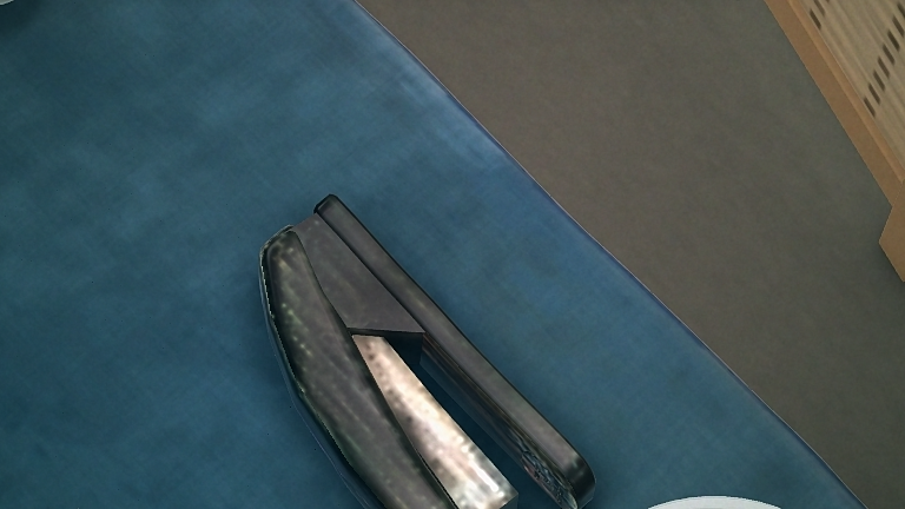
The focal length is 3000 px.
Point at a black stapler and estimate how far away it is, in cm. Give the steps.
Position in the image: (347, 301)
Endpoints: (331, 462), (465, 335)
Span in pixels = √((465 - 331)² + (462 - 335)²) = 185 px
Actual span ≈ 5.5 cm
Distance from the camera = focal length · actual span / span in pixels = 3000 · 5.5 / 185 = 89.2 cm
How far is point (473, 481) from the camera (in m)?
0.884
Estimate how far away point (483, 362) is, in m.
0.890
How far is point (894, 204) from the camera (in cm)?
172.4
